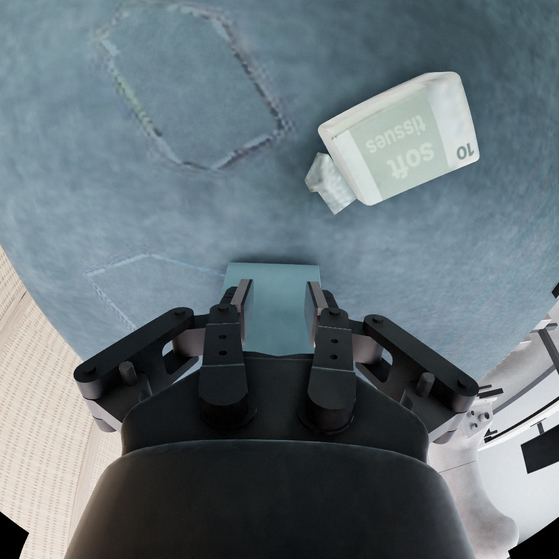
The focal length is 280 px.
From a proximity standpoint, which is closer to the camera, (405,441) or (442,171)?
(405,441)

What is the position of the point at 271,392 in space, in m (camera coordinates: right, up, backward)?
(-0.002, -0.032, -0.073)

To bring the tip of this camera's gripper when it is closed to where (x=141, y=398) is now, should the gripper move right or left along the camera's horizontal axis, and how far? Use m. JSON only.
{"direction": "left", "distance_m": 0.044}

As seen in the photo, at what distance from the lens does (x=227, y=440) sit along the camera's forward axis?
0.105 feet

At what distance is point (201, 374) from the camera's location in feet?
0.216

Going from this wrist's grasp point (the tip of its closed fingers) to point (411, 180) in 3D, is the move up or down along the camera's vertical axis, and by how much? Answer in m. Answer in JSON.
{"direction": "up", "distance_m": 0.066}

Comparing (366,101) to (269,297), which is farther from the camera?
(269,297)

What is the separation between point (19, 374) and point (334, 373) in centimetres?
108.6

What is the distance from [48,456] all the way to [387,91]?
117.2cm

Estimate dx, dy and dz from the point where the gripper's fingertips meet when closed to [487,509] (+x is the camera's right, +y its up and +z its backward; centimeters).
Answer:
(40.4, -43.4, -12.8)

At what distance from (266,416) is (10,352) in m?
1.081

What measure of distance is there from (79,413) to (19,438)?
274 millimetres

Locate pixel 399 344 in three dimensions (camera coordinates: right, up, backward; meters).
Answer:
(0.045, -0.024, -0.094)

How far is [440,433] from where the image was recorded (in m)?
0.068

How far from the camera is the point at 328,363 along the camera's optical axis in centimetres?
7.7

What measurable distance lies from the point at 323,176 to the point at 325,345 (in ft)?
0.323

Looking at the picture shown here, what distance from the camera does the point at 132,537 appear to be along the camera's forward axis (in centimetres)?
1.7

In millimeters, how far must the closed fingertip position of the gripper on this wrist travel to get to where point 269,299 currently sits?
27

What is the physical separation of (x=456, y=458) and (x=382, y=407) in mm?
582

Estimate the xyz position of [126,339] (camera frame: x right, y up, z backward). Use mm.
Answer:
(-56, -22, -89)

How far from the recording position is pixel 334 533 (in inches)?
0.71

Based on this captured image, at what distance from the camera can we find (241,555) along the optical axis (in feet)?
0.051

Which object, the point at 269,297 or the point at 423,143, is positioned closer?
the point at 423,143

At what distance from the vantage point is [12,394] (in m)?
0.541

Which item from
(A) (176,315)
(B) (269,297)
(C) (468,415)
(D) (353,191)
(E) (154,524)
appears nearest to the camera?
(E) (154,524)

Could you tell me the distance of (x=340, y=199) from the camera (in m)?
0.153

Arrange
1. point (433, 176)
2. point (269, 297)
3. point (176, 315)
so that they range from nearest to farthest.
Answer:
point (176, 315), point (433, 176), point (269, 297)
